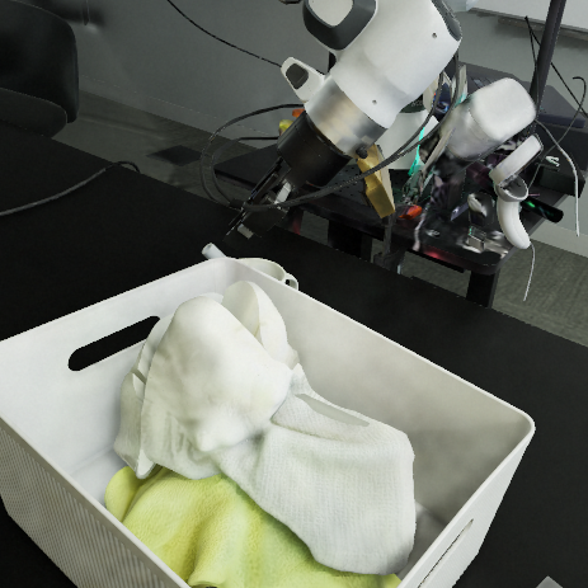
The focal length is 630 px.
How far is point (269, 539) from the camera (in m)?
0.54
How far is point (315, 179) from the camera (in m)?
0.70
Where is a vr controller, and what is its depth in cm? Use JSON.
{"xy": [517, 160], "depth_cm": 97.0}
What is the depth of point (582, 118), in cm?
142.5
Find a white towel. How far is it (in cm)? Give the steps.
Location: (305, 457)
Edges: (138, 354), (413, 482)
Span in the image = √((413 - 138)² + (482 - 354)²) = 303 px
Physical span ≈ 27.9 cm
Depth = focal length · physical span / span in the image = 630 · 27.9 / 303 = 58.0 cm
